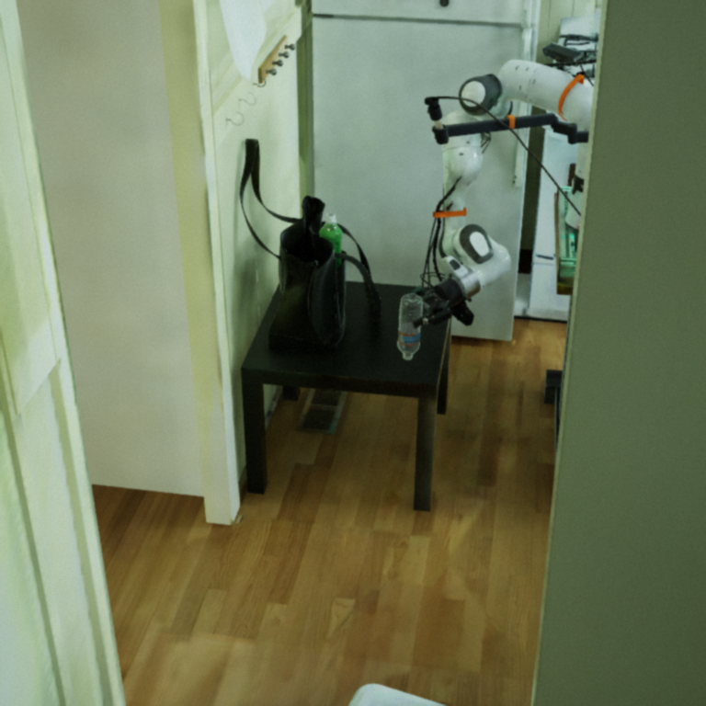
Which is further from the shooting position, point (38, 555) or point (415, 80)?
point (415, 80)

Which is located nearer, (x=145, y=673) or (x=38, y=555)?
(x=38, y=555)

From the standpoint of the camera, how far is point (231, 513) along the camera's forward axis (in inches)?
126.04

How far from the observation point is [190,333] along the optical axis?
2.892 metres

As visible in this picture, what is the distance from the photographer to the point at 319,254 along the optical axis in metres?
3.186

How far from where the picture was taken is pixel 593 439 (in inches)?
55.51

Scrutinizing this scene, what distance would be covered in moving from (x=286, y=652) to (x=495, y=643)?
1.738 feet

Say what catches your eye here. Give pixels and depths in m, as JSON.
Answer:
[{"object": "large paper sheet", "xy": [250, 15], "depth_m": 2.779}, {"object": "black tote bag", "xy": [302, 281], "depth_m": 3.050}, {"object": "clear plastic water bottle", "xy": [410, 338], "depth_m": 3.064}]

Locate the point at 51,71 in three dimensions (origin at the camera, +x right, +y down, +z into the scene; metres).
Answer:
(-0.729, -0.682, 2.713)

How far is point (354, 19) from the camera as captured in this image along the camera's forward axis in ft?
11.596

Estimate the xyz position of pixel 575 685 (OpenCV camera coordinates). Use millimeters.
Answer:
(325, 486, 1639)

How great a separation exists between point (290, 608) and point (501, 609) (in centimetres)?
55.7

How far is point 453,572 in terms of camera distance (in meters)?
3.071

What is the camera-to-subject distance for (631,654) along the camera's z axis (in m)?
1.589

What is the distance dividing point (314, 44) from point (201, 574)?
1704 mm

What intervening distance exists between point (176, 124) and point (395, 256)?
1473 millimetres

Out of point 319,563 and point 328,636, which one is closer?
point 328,636

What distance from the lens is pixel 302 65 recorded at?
375.5 centimetres
